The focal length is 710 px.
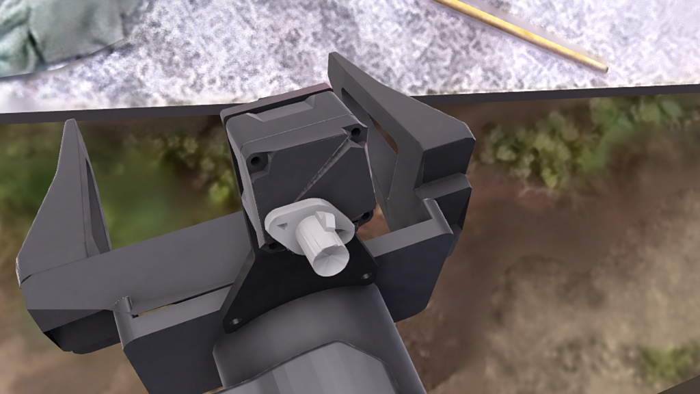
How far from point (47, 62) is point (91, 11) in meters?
0.036

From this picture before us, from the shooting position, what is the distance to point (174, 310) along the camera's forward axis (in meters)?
0.197

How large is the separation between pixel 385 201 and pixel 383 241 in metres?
0.070

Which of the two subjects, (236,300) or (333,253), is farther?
(236,300)

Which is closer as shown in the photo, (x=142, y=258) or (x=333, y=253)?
(x=333, y=253)

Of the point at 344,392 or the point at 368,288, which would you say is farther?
the point at 368,288

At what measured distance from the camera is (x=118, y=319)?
7.75 inches

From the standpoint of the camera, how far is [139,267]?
204 millimetres

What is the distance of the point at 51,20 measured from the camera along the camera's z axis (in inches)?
14.71

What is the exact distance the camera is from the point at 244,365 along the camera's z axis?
0.668 feet

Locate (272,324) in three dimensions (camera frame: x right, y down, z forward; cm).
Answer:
(-2.2, 3.6, 20.3)

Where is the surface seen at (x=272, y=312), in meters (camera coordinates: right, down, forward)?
(-0.022, 0.033, 0.204)

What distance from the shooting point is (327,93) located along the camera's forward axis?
0.508 ft

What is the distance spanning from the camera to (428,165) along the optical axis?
0.239 metres

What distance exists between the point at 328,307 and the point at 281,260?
0.104ft

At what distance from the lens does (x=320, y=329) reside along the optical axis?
7.91 inches

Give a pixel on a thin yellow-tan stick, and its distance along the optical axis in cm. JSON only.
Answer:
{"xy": [495, 24], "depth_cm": 44.7}

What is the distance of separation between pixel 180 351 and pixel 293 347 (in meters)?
0.037
